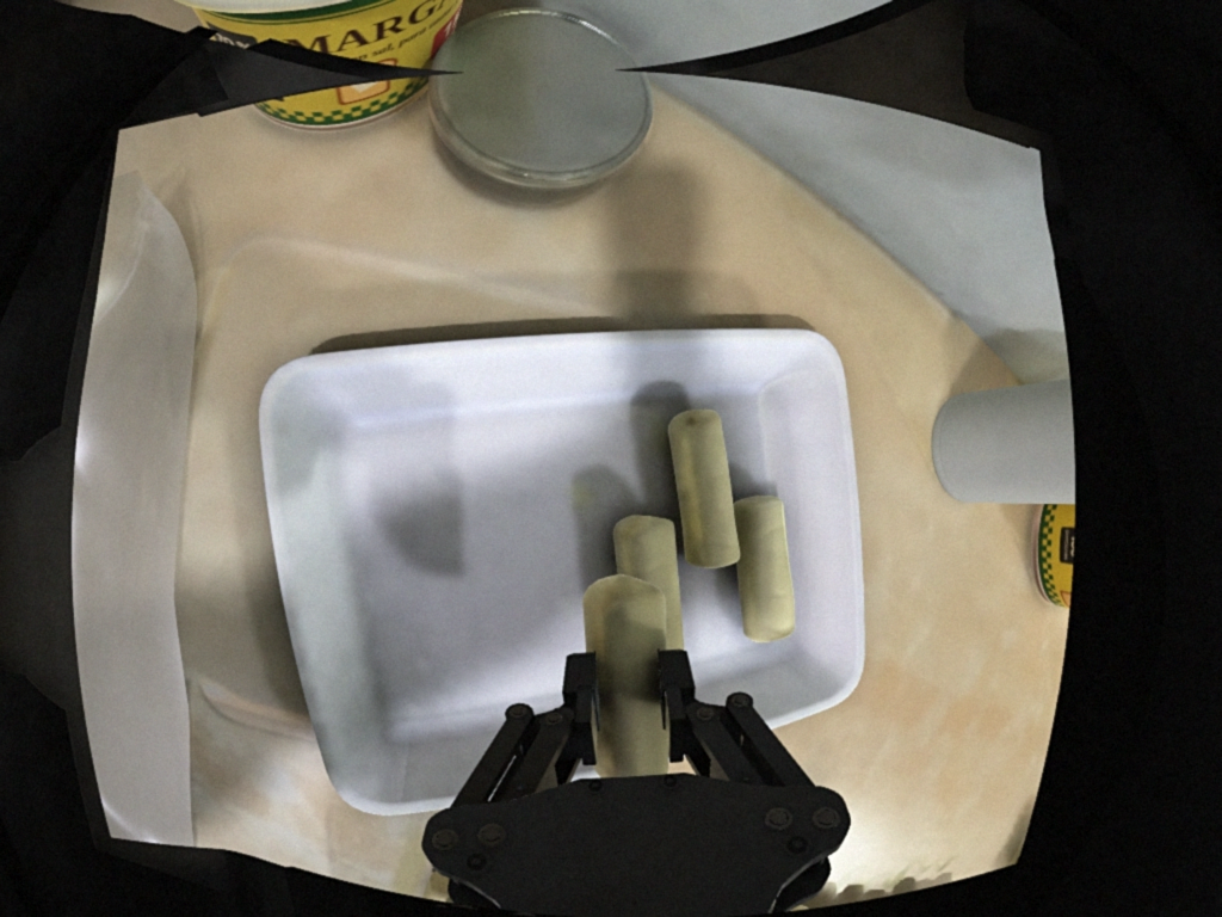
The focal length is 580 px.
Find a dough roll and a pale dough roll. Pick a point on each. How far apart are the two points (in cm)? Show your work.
Dough roll: pixel (708, 514), depth ≈ 23.3 cm
Pale dough roll: pixel (765, 536), depth ≈ 24.7 cm
Difference in the image plane ≈ 3.1 cm
Depth difference = 24.7 - 23.3 = 1.4 cm
Total distance = √(difference in the image plane² + depth difference²) = √(3.1² + 1.4²) = 3.4 cm
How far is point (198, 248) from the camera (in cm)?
19.8
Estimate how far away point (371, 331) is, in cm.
22.2
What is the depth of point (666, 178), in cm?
26.4
